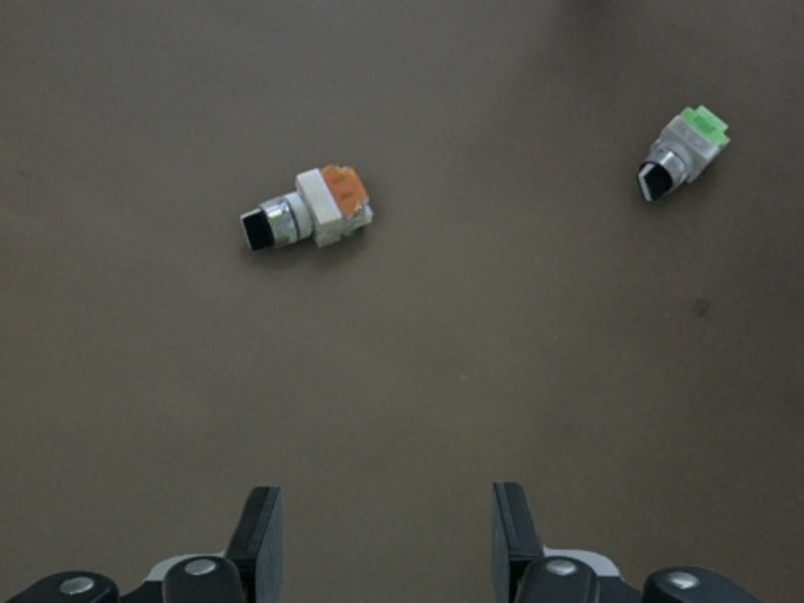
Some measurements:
Question: Please find the distance between the spot at pixel [735, 357] and the gripper's fingertips.
Answer: 42.1 cm

Question: Left or right: where is the spot at pixel [281, 319] relative to the jaws?
Answer: left

Question: The spot at pixel [286, 178], left or right of the fingertips, and how much?
Answer: 7.0 cm left

